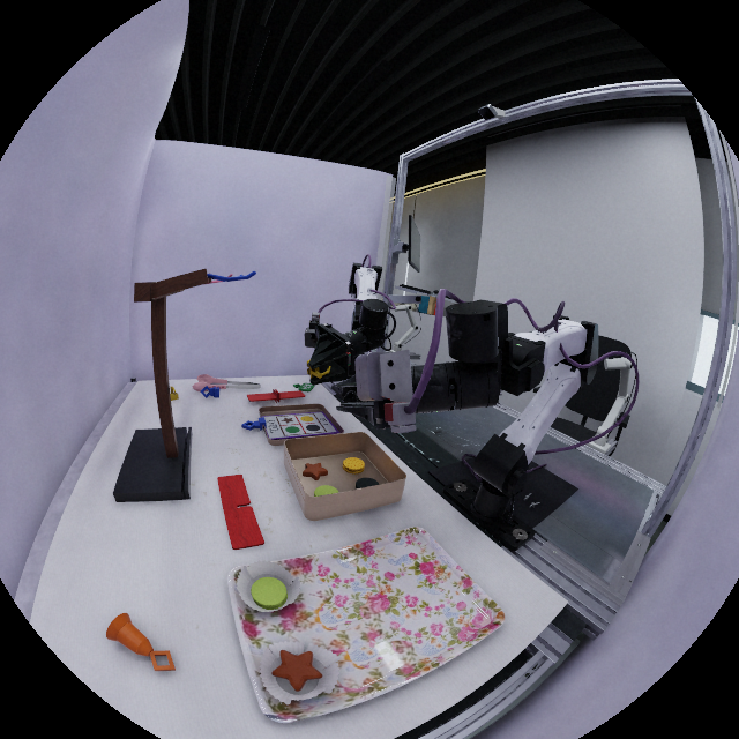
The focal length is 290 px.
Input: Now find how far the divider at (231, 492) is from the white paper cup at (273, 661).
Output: Roughly 313 mm.
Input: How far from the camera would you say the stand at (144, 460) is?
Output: Roughly 436 mm.
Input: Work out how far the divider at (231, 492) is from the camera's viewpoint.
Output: Roughly 444 mm.
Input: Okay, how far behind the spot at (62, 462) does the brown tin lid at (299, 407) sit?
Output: Roughly 504 mm.
